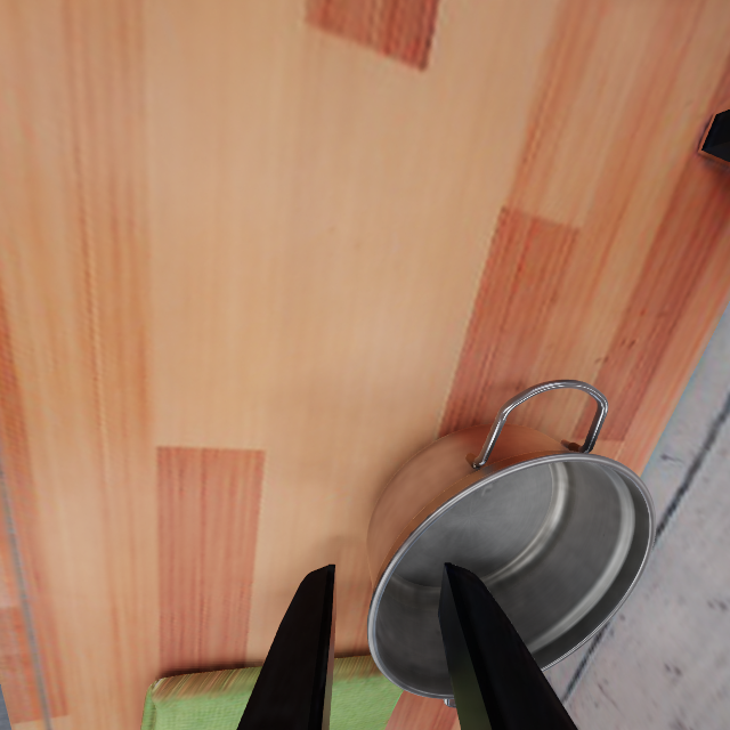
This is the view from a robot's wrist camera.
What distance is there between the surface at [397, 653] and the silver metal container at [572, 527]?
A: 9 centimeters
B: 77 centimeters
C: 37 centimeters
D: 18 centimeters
A: 9 centimeters

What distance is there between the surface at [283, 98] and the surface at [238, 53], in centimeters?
1 centimeter.

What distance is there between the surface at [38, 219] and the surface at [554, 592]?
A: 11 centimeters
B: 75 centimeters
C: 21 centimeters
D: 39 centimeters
C: 21 centimeters

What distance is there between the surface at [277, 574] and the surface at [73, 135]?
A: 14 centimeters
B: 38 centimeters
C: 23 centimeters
A: 14 centimeters

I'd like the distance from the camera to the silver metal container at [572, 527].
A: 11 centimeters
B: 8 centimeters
A: 11 centimeters

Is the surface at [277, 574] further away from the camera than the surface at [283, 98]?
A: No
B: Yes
B: Yes

